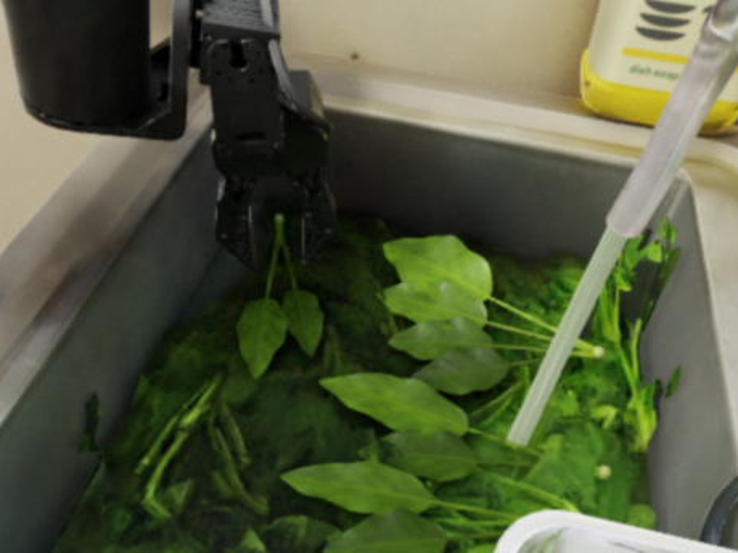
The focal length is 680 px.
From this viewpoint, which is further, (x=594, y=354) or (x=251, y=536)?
(x=594, y=354)

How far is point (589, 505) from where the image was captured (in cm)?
48.2

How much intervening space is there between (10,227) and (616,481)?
3.062 feet

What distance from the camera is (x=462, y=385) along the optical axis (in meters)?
0.54

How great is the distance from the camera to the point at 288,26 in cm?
69.2

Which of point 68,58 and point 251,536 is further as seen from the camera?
point 251,536

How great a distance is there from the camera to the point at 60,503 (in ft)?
1.54

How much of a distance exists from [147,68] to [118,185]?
0.13 meters

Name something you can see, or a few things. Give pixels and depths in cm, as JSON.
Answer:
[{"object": "spinach stalk", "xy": [258, 352], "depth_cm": 56.6}, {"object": "green leafy plant", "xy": [454, 293], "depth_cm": 60.3}]

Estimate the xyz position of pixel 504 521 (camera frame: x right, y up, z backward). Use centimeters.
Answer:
(9.6, -17.3, -48.3)

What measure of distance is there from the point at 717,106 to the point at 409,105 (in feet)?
0.86

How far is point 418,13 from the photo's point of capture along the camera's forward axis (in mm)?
650

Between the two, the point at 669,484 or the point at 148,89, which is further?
the point at 669,484

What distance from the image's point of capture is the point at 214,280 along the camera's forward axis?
64.0cm

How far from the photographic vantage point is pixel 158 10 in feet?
2.34

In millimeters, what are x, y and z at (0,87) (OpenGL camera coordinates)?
(-456, 235, -843)

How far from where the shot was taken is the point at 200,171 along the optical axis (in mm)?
583

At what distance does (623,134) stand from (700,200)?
0.301 feet
